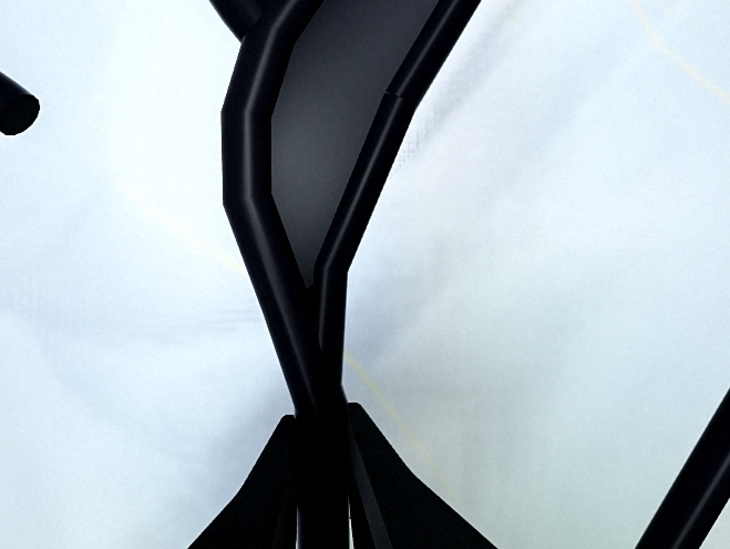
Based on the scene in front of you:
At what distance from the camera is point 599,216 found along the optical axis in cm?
21.0

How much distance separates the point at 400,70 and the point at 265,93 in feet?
0.097

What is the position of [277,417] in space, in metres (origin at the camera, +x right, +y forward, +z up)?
(-0.044, 0.215, -0.070)

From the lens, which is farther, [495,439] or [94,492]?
[94,492]

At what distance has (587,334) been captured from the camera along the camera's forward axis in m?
0.211

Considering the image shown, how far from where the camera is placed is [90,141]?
0.473 ft

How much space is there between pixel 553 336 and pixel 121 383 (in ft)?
0.677

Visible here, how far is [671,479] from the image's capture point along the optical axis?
21.6cm

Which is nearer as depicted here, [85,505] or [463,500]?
[463,500]

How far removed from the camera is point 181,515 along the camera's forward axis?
0.783 feet

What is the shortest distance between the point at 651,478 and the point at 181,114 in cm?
25.0

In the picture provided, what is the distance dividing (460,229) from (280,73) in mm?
128

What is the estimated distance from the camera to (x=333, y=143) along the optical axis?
0.096 meters

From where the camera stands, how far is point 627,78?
210 mm

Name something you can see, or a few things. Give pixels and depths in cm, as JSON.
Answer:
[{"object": "black hanger", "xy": [331, 159], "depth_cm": 9.6}]

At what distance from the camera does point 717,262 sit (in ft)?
0.695

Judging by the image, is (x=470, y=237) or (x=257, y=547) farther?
(x=470, y=237)

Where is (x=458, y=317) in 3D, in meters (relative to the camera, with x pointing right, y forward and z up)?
(0.042, 0.212, -0.020)
